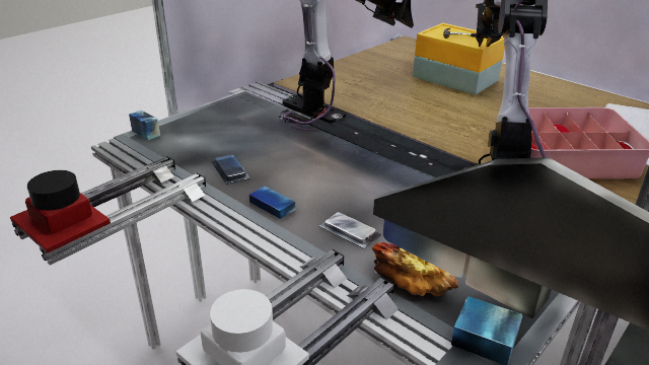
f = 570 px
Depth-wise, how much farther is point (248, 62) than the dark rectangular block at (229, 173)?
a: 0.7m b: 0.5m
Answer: b
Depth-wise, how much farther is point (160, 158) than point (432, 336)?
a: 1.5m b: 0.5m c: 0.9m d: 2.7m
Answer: b
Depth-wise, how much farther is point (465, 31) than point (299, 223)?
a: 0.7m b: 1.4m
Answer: a
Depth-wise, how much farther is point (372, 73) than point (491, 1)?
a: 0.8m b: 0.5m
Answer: b
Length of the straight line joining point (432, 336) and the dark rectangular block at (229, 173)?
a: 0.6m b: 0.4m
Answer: a
